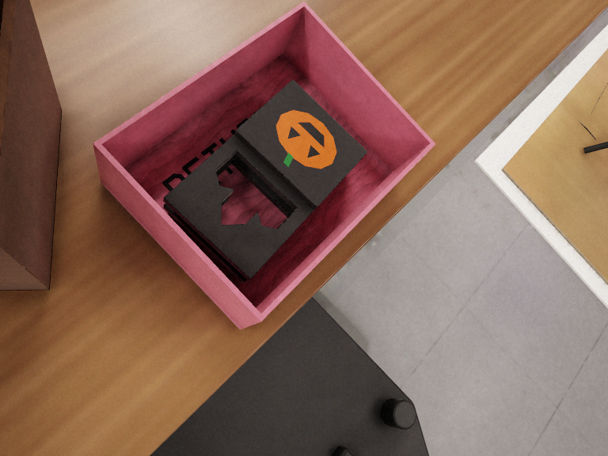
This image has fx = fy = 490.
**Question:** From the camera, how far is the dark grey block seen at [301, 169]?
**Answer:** Roughly 286 mm

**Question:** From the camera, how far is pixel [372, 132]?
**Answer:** Roughly 336 mm

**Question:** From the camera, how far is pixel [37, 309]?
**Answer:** Roughly 263 mm

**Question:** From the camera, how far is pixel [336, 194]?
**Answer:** Roughly 330 mm

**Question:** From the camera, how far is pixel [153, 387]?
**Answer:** Roughly 270 mm

